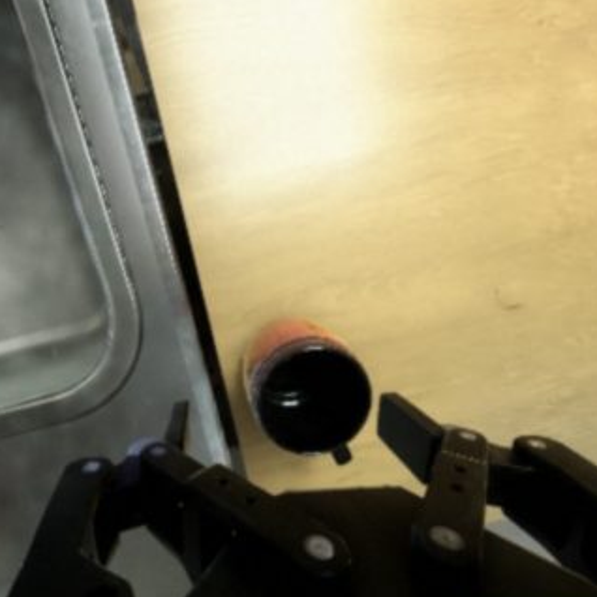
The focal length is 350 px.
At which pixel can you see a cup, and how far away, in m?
(312, 397), 0.351 m

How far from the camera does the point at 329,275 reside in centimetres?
35.7

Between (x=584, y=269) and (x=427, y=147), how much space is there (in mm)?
210

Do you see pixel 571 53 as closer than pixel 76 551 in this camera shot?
No

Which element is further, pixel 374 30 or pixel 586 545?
pixel 374 30

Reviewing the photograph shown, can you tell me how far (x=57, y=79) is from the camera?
27.7 centimetres

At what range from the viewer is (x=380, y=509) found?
0.086 metres

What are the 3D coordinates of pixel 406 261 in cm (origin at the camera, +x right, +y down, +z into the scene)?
(9.3, -2.8, 37.6)

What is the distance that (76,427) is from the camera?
0.309 metres

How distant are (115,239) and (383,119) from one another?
257 millimetres

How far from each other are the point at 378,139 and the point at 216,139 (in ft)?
0.465

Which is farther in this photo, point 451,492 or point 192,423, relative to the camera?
point 192,423

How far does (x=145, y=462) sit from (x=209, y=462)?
11.72 inches

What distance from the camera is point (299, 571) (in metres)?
0.060

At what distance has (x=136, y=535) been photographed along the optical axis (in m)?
0.338

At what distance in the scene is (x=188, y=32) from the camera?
30.1cm

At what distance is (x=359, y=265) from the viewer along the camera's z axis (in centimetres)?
36.4

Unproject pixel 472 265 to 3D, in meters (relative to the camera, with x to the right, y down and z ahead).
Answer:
(0.158, -0.024, 0.395)
